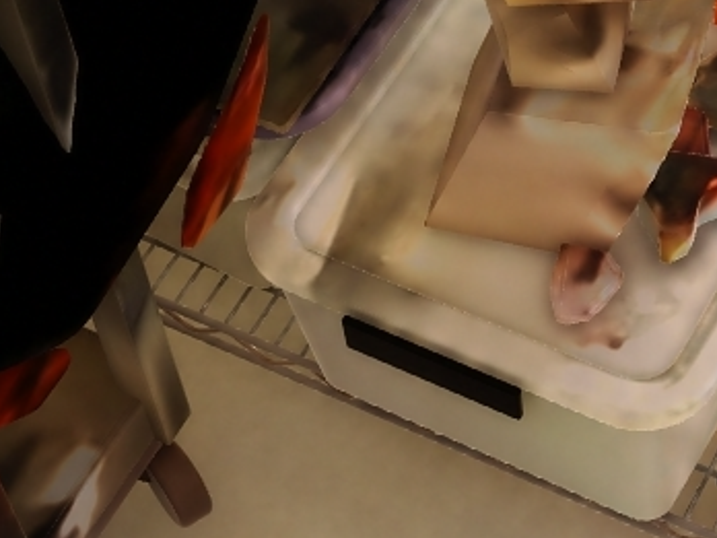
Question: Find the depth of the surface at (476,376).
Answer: Its depth is about 1.26 m.

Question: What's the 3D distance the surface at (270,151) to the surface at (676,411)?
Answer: The distance is about 0.31 m.

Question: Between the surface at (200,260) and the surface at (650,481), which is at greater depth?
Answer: The surface at (200,260), I'd say.

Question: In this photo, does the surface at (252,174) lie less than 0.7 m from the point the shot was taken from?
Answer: No.

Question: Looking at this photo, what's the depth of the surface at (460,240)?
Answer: It's about 1.32 m away.

